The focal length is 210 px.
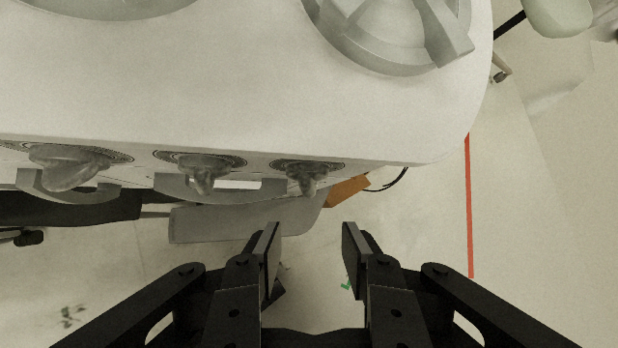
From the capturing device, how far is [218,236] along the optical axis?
0.314 metres

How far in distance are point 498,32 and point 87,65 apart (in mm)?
1812

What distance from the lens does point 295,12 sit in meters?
0.133

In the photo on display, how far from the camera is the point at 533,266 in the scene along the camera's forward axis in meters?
1.342

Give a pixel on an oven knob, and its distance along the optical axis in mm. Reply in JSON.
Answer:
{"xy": [306, 179], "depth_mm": 153}

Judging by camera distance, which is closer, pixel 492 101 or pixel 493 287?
pixel 493 287

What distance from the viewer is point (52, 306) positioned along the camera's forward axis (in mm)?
734

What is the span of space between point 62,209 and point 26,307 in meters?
0.663

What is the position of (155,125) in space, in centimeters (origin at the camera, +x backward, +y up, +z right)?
(-10.3, 2.3, -7.3)

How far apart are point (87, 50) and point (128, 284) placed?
1015 mm

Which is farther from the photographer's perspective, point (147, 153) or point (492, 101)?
point (492, 101)

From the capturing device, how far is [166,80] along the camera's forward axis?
10.7cm

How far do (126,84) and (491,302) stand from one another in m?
0.166

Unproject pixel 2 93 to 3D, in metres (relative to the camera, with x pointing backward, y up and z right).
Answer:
(-0.090, 0.034, -0.129)

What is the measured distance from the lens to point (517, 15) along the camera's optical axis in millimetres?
1140

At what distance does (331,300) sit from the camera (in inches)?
38.73

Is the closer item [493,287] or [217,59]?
[217,59]

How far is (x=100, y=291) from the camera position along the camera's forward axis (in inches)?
30.47
